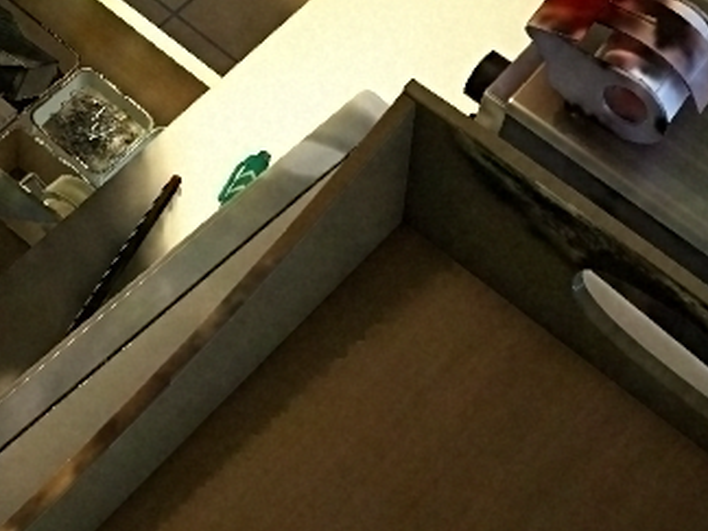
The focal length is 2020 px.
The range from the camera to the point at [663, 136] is 102.8 centimeters.
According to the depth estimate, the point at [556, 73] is 104.0 centimeters from the camera.
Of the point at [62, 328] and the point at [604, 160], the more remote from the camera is the point at [62, 328].
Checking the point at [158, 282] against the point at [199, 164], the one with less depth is the point at [158, 282].
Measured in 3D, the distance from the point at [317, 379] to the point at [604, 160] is 23.4 centimeters.
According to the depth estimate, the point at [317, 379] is 89.5 centimeters from the camera.
